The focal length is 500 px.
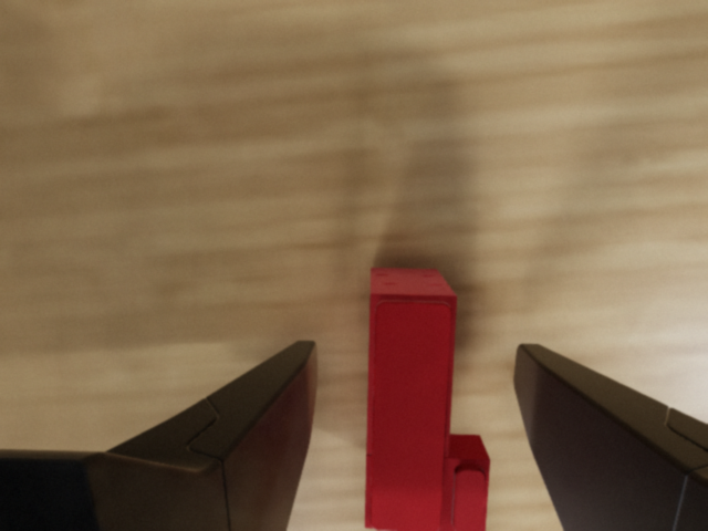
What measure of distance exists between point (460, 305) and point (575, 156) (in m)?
0.043

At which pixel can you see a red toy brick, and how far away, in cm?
(434, 486), 9.5 cm

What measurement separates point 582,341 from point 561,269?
0.062 ft

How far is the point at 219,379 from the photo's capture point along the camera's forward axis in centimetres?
12.6

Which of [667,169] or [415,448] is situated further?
[667,169]

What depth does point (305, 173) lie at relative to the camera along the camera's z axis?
0.117 m

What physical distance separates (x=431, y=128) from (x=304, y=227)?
0.123ft

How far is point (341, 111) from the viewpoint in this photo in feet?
0.374

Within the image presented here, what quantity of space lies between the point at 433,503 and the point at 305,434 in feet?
0.091

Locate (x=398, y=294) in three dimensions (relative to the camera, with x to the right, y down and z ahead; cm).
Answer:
(0.8, 0.5, 9.1)

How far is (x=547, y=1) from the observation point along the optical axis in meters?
0.109

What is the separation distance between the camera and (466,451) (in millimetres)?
98

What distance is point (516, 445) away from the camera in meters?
0.126

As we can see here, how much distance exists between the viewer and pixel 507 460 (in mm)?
127

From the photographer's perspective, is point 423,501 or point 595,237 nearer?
point 423,501

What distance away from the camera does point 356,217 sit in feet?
0.387

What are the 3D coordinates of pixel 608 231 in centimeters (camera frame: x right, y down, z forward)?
(6.0, -0.8, 11.6)
